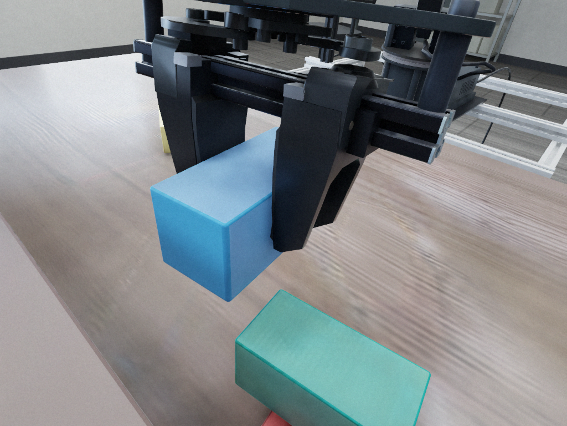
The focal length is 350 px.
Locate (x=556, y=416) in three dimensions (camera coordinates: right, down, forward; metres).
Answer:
(0.129, 0.096, 0.164)

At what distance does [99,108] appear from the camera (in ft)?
1.390

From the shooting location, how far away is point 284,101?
0.265ft

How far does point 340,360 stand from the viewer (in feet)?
0.380

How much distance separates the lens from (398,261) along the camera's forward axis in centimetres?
24.3

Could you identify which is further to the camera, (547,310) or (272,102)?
(547,310)

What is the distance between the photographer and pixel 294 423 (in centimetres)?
12.2

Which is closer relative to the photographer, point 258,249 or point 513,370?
point 258,249

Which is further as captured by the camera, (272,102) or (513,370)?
(513,370)

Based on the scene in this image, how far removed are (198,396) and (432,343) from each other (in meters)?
0.126

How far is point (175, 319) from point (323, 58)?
2.188 feet

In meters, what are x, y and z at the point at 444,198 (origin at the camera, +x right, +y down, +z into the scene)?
(0.146, -0.013, 0.314)

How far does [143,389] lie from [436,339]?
154mm

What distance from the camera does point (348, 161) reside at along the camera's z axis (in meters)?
0.088

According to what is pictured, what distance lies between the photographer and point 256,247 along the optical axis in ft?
0.324

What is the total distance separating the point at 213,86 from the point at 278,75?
0.023 metres

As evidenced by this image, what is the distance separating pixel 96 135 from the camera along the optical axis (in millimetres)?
365
